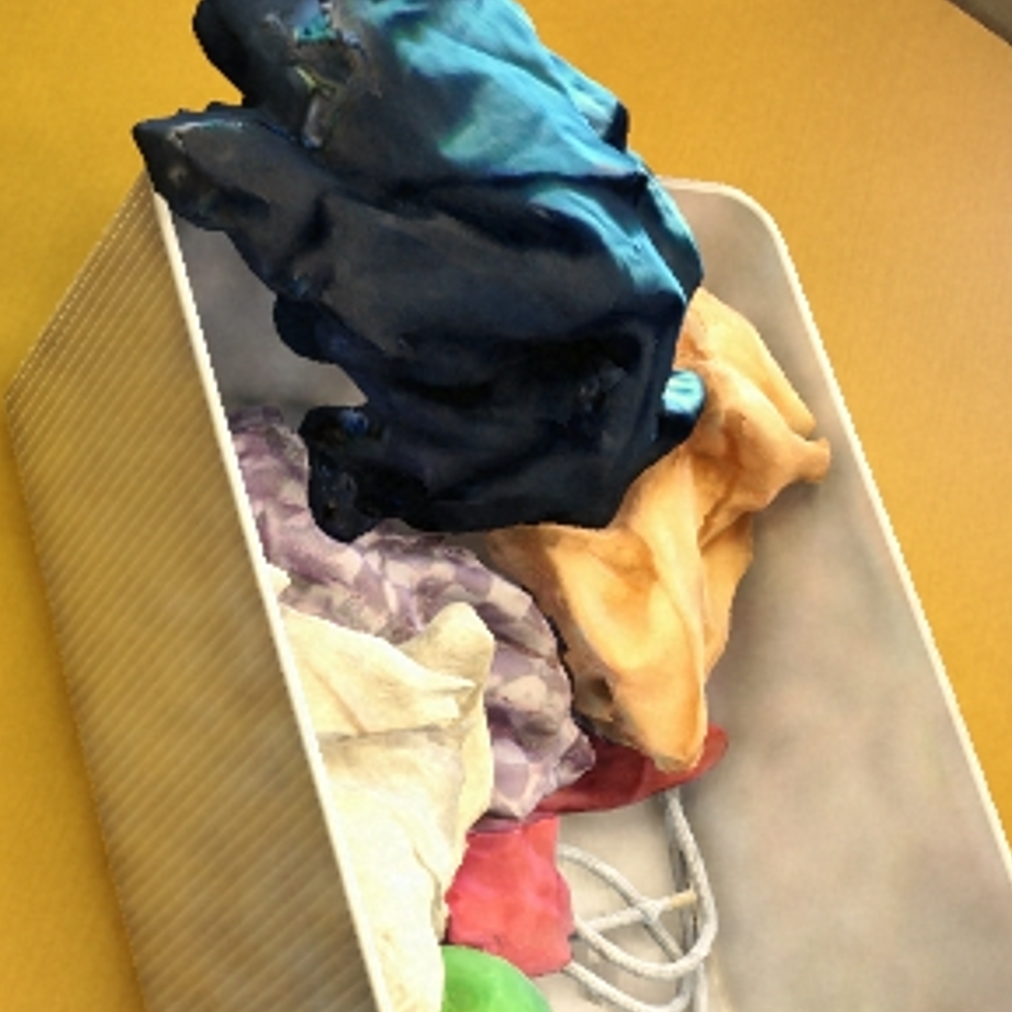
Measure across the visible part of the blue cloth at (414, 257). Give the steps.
Real size ≈ 15.1 cm
Edge pixels: (276, 325), (633, 152)
Apparent size = sqrt((633 - 276)^2 + (325 - 152)^2) = 397 px
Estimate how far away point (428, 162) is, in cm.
97.4
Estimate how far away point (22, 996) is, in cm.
99.5
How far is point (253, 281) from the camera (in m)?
1.101
